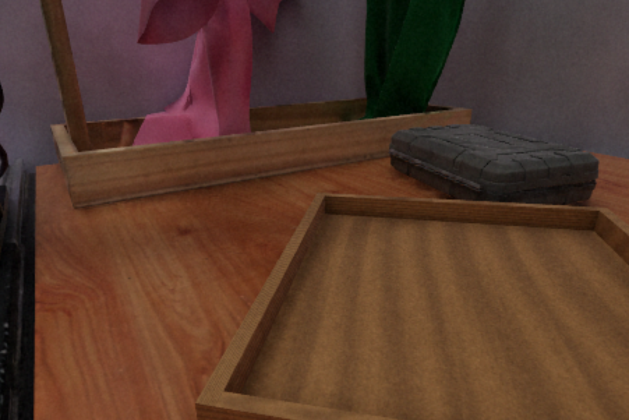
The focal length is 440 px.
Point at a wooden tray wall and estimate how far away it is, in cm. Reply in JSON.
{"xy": [513, 216], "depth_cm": 35.6}
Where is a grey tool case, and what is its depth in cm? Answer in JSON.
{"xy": [501, 179], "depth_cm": 38.0}
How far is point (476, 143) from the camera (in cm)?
45.9
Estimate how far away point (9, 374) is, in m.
0.226
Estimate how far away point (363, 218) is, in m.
0.382
